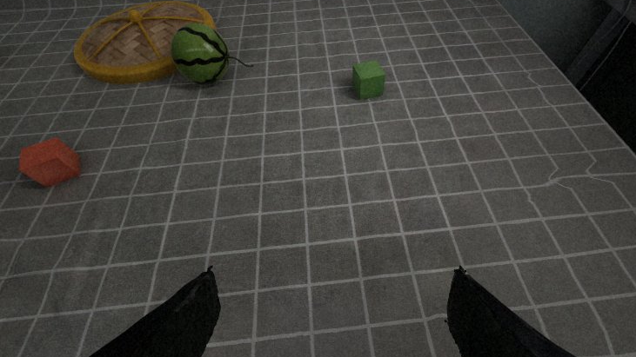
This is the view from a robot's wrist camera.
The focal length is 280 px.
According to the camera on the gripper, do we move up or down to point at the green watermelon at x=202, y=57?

Up

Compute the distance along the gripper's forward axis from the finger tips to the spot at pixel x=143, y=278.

12 centimeters

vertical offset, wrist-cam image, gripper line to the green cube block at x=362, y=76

Up by 7 centimeters

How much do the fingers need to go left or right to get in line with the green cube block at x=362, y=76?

Right by 4 centimeters

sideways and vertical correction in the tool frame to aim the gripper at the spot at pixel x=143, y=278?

Left by 18 centimeters; down by 10 centimeters

